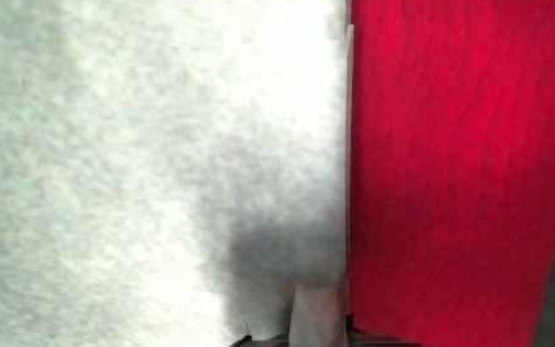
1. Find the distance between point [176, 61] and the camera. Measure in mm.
111
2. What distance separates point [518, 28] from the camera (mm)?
104
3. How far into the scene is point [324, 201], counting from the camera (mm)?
118
